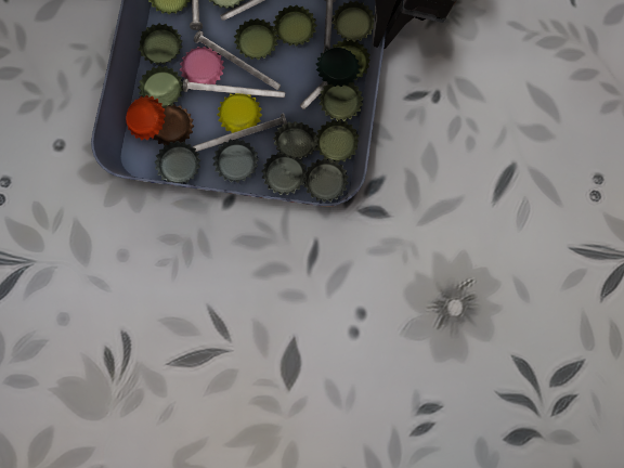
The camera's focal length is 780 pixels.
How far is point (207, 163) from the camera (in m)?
0.56
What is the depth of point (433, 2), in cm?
41.7
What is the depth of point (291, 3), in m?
0.58
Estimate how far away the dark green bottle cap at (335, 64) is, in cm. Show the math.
Actual size ≈ 3.0 cm
Edge pixels: (323, 53), (353, 82)
Size in the image = √((353 - 323)² + (82 - 53)²) = 42 px
Distance from the camera = focal length · actual size / size in the image = 780 · 3.0 / 42 = 55.7 cm
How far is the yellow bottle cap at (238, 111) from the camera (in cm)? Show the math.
Actual size ≈ 2.9 cm
Edge pixels: (220, 117), (258, 105)
Size in the image = √((258 - 220)² + (117 - 105)²) = 40 px
Distance from the camera = focal length · actual size / size in the image = 780 · 2.9 / 40 = 56.5 cm
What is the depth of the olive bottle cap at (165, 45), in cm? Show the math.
Actual size ≈ 2.9 cm
Edge pixels: (140, 39), (179, 49)
Size in the image = √((179 - 140)² + (49 - 39)²) = 40 px
Distance from the camera = focal length · actual size / size in the image = 780 · 2.9 / 40 = 56.5 cm
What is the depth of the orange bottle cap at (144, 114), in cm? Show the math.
Actual size ≈ 3.0 cm
Edge pixels: (141, 96), (149, 137)
Size in the image = √((149 - 141)² + (137 - 96)²) = 42 px
Distance from the camera = focal length · actual size / size in the image = 780 · 3.0 / 42 = 55.7 cm
